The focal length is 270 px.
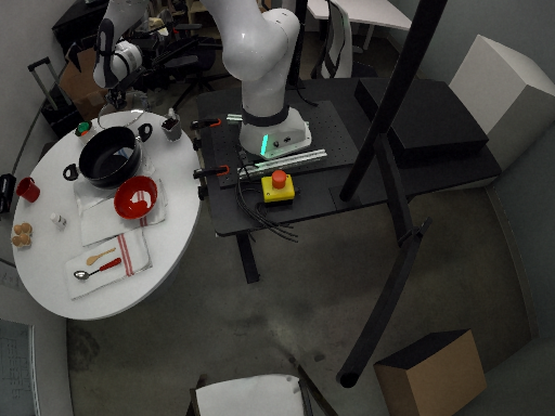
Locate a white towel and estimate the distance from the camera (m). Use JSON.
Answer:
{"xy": [132, 255], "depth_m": 0.754}

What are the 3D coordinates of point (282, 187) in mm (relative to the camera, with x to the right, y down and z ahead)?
(13, -52, 696)

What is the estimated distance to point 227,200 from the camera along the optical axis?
74.8cm

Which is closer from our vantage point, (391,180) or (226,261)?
(391,180)

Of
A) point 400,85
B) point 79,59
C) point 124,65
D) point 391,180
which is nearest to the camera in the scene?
point 400,85

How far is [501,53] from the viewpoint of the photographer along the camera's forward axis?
92.3cm

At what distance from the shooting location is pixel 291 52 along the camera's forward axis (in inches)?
21.88

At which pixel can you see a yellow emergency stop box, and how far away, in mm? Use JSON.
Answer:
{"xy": [285, 195], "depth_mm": 701}

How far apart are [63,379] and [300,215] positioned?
1686 millimetres

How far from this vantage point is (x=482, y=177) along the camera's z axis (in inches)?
33.41

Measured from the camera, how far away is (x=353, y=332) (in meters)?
1.333

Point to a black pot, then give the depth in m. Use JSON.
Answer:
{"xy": [103, 160], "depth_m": 0.908}

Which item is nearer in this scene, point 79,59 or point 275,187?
point 275,187

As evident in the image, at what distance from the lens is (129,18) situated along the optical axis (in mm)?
502

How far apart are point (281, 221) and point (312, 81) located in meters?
0.642

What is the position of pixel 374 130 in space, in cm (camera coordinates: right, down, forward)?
(19.5, -15.6, 50.0)

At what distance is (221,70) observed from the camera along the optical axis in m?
2.258

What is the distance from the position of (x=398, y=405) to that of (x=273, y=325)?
805mm

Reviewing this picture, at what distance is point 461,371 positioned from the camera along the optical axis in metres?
0.897

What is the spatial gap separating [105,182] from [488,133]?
185.1cm
